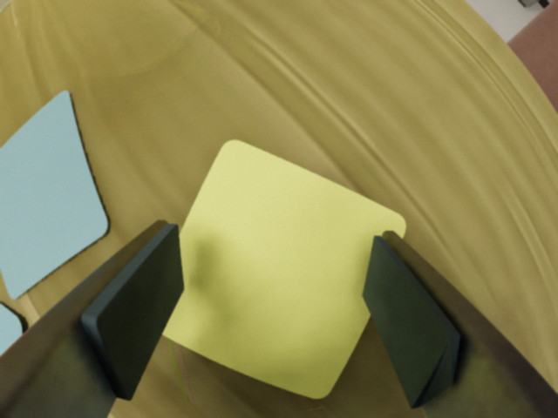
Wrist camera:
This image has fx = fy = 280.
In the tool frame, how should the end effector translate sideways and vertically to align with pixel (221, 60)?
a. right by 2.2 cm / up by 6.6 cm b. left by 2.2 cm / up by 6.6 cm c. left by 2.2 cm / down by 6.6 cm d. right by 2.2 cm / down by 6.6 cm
b.
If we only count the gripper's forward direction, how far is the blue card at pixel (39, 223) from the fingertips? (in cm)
1.8 cm
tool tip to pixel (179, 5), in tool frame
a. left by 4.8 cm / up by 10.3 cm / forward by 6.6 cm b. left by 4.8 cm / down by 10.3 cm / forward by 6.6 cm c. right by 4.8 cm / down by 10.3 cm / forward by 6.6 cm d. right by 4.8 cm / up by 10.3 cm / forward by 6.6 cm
a.
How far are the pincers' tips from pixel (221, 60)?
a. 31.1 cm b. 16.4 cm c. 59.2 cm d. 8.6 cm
d.
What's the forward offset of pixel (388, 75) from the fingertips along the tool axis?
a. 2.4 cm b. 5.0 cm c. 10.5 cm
b.
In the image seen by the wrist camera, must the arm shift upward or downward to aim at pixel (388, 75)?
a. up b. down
a.
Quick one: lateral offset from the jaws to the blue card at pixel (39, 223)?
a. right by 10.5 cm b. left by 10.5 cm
b.
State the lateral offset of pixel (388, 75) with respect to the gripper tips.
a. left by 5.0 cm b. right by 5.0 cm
b.
